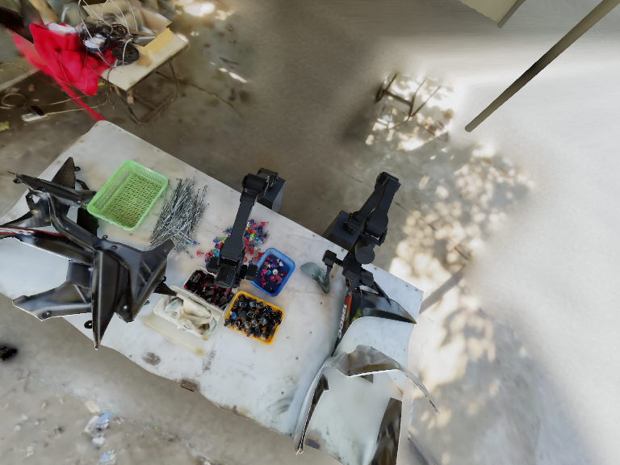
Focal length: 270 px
Let me know the depth of the green plastic basket at (131, 167).
A) 27.3 in B) 45.1 in
B)
Let me know the depth of the black motorcycle panel at (140, 262).
A) 8.7 in B) 4.2 in C) 38.8 in D) 18.4 in
C)
Let me know the depth of the blue bin at (270, 251).
A) 76.0 in B) 46.3 in C) 124.8 in
B)
Let me know the depth of the grey cowl at (365, 366).
A) 51.8 in B) 32.1 in C) 83.7 in
B)
Let me know the depth of the red bag at (48, 48).
A) 8.8 in B) 52.4 in C) 28.9 in D) 16.0 in
B)
